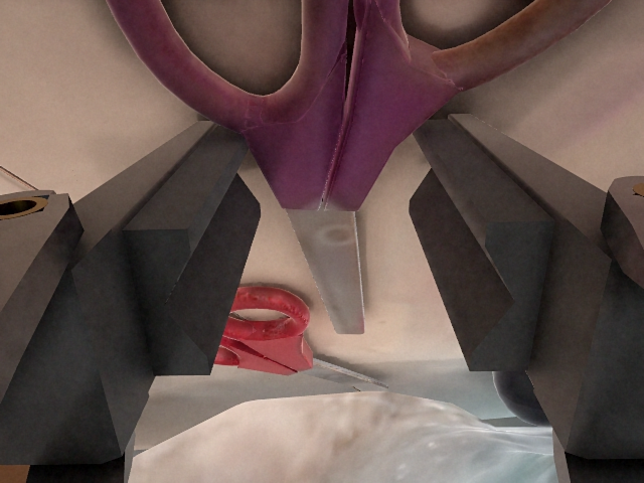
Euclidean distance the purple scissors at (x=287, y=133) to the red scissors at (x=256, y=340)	124 millimetres
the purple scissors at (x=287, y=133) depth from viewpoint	96 millimetres
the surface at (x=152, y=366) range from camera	66 millimetres
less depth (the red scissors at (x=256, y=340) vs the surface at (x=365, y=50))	the surface at (x=365, y=50)
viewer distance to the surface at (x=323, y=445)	240 millimetres
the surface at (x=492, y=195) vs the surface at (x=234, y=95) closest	the surface at (x=492, y=195)
